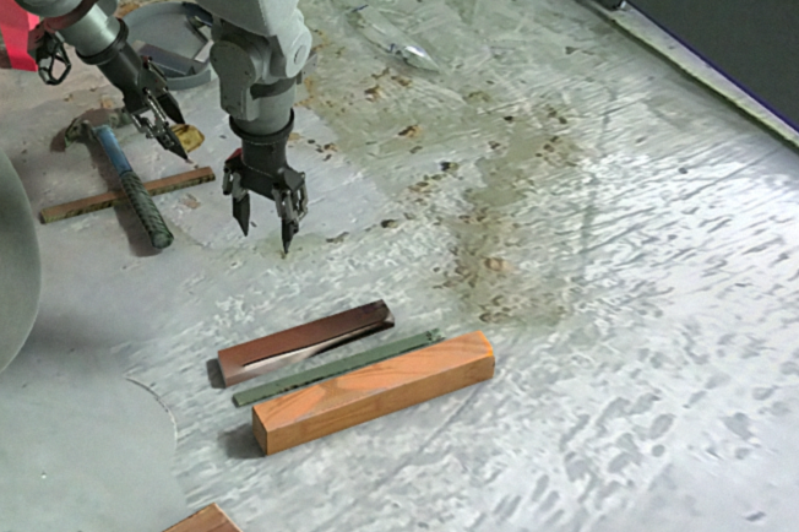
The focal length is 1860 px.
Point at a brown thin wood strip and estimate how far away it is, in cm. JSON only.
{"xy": [68, 207], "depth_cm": 245.4}
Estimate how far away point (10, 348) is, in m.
2.185
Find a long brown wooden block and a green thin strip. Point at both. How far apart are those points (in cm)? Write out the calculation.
Long brown wooden block: at (305, 410), depth: about 220.2 cm
Green thin strip: at (408, 345), depth: about 233.4 cm
Gap across the image: about 14.8 cm
Depth gap = 233.4 - 220.2 = 13.2 cm
Distance = sqrt(gap across the image^2 + depth gap^2) = sqrt(14.8^2 + 13.2^2) = 19.8 cm
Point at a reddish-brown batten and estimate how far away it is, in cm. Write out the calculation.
Pixel: (303, 342)
Opposite edges: (220, 369), (392, 312)
Size in the image = sqrt((392 - 220)^2 + (369 - 312)^2) = 181 px
Real size: about 23.2 cm
Depth = focal length * real size / size in the image = 1860 * 23.2 / 181 = 238.4 cm
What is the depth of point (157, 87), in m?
2.399
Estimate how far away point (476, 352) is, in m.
2.272
